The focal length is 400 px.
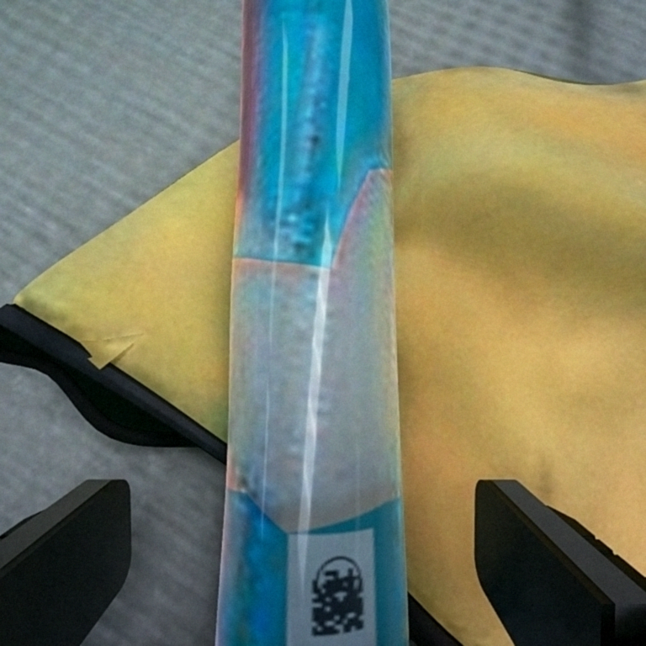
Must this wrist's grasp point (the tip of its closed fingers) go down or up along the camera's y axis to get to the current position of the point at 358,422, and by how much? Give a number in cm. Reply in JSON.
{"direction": "up", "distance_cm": 2.0}

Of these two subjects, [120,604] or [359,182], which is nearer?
[359,182]

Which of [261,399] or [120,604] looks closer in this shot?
[261,399]

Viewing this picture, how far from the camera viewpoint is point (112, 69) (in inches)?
6.72

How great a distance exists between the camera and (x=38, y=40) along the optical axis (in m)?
0.174

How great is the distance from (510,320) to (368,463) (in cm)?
7.1

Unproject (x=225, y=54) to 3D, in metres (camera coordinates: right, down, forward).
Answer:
(-0.042, -0.116, 0.172)

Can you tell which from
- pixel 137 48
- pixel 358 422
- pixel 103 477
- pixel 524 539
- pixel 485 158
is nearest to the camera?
pixel 524 539

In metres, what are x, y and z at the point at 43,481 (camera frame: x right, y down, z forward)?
(-0.092, 0.052, 0.132)

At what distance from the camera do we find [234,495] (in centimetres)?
9.2

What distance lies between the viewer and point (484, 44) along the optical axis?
6.84 inches

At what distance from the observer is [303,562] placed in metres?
0.081

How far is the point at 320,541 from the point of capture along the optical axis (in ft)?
0.268

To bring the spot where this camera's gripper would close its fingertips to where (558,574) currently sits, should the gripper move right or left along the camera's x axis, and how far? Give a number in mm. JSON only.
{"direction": "right", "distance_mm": 36}

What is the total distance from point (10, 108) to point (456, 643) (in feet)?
0.830

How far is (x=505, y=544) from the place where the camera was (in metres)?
0.069

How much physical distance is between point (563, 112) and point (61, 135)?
0.184 meters

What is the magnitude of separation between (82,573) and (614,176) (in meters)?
0.143

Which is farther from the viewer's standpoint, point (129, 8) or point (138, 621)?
point (129, 8)

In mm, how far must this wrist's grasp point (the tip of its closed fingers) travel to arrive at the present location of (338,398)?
27

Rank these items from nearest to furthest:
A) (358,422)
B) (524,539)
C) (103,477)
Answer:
(524,539), (358,422), (103,477)

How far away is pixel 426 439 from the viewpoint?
0.408 feet

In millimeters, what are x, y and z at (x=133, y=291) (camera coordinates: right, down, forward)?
(-53, -9, 112)

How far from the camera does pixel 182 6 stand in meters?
0.178

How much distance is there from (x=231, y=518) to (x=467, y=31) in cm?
20.9

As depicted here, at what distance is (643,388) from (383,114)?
0.113 meters

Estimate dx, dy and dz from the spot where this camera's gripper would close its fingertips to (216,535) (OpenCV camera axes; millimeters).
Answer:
(-30, 27, 45)
